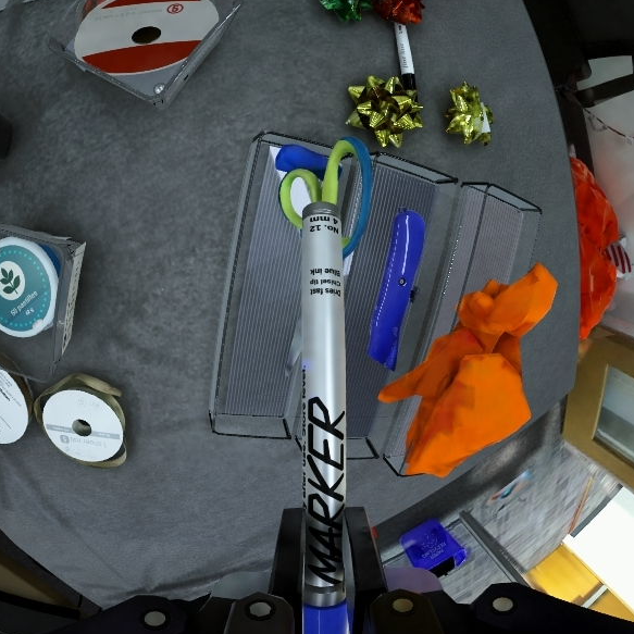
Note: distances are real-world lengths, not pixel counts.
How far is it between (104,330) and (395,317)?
24.8cm

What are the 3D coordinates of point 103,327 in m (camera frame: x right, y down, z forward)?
(-0.183, 0.010, 0.270)

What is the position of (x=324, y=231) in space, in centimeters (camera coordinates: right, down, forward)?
(0.2, -2.6, 10.5)

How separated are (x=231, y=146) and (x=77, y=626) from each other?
0.295m

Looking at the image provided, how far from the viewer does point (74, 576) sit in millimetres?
343

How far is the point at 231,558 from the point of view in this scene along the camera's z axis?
40.3cm

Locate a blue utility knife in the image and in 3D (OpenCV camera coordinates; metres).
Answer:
[392,309], at (0.061, -0.006, 0.284)

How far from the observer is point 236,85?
24.2 centimetres

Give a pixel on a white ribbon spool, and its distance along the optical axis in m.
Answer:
(69,407), 0.260 m

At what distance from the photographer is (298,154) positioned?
0.849 ft

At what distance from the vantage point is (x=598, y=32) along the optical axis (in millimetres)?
543

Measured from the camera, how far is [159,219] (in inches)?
10.24

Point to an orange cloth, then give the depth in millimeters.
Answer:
[468,369], 242 millimeters

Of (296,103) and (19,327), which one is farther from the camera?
(296,103)

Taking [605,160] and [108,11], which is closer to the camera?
[108,11]

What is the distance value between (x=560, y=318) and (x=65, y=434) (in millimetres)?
639

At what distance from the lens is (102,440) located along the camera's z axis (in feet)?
0.919

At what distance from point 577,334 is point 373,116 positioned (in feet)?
1.598

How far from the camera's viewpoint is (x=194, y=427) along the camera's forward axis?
321 mm

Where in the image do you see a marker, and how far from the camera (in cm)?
(325,246), 10.4 cm

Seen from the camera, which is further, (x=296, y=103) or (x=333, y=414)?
(x=296, y=103)
